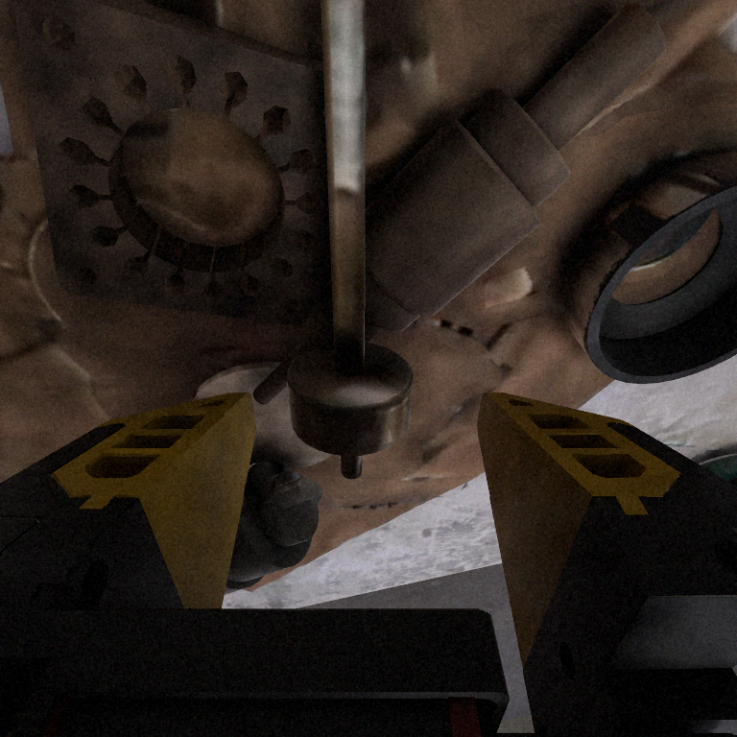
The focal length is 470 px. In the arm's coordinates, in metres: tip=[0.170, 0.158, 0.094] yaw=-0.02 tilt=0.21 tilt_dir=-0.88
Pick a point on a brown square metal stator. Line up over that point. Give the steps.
Brown square metal stator: pixel (100, 84)
Going straight down, the gripper lands at: (357, 358)
Error right in the picture ≈ -0.052 m
Error up in the picture ≈ 0.078 m
Picture right, in the arm's axes = (cos(yaw), sin(yaw)) = (cos(-0.02), sin(-0.02)) = (1.000, -0.020)
Picture up, in the arm's axes = (-sin(yaw), cos(yaw)) = (0.020, 1.000)
Move = error right × picture right + error up × picture up = -0.052 × (1.000, -0.020) + 0.078 × (0.020, 1.000) = (-0.050, 0.079) m
New position = tip + move = (0.170, 0.158) + (-0.050, 0.079) = (0.120, 0.237) m
Length of the move = √((-0.050)² + 0.079²) = 0.093 m
Already lined up (within 0.02 m)? 0.093 ≥ 0.02, so no
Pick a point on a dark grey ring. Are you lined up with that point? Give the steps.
Dark grey ring: pixel (615, 345)
Going straight down, the gripper lands at: (357, 358)
Error right in the picture ≈ 0.100 m
Error up in the picture ≈ -0.015 m, after correcting for the viewing angle (in raw pixels, the point is above the landing spot)
Picture right, in the arm's axes = (cos(yaw), sin(yaw)) = (cos(-0.02), sin(-0.02)) = (1.000, -0.020)
Picture up, in the arm's axes = (-sin(yaw), cos(yaw)) = (0.020, 1.000)
Move = error right × picture right + error up × picture up = 0.100 × (1.000, -0.020) + (-0.015) × (0.020, 1.000) = (0.100, -0.017) m
New position = tip + move = (0.170, 0.158) + (0.100, -0.017) = (0.270, 0.141) m
Length of the move = √(0.100² + (-0.017)²) = 0.101 m
Lined up (within 0.02 m)? 0.101 ≥ 0.02, so no
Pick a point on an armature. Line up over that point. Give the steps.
Armature: pixel (424, 256)
Going straight down, the gripper lands at: (357, 358)
Error right in the picture ≈ 0.016 m
Error up in the picture ≈ 0.041 m
Picture right, in the arm's axes = (cos(yaw), sin(yaw)) = (cos(-0.02), sin(-0.02)) = (1.000, -0.020)
Picture up, in the arm's axes = (-sin(yaw), cos(yaw)) = (0.020, 1.000)
Move = error right × picture right + error up × picture up = 0.016 × (1.000, -0.020) + 0.041 × (0.020, 1.000) = (0.017, 0.041) m
New position = tip + move = (0.170, 0.158) + (0.017, 0.041) = (0.187, 0.199) m
Length of the move = √(0.017² + 0.041²) = 0.044 m
Already lined up (within 0.02 m)? 0.044 ≥ 0.02, so no
